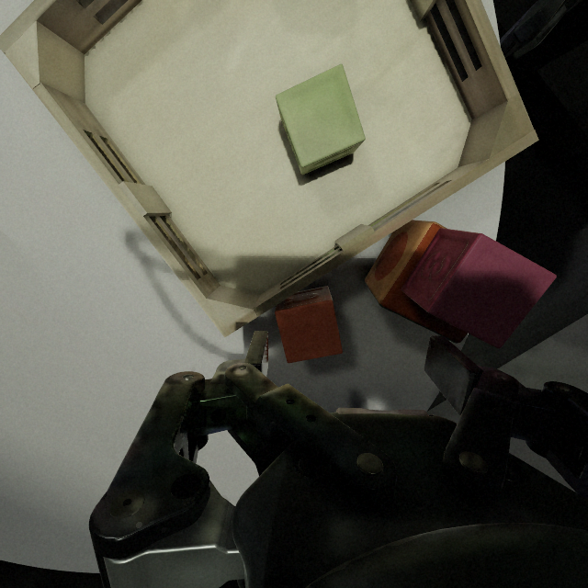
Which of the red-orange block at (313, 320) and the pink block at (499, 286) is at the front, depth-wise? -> pink block
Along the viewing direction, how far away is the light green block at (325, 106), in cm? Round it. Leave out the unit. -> 22
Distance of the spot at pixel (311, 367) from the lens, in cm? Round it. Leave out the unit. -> 34
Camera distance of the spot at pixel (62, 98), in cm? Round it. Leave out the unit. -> 24
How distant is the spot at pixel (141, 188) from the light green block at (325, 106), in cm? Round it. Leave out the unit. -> 17
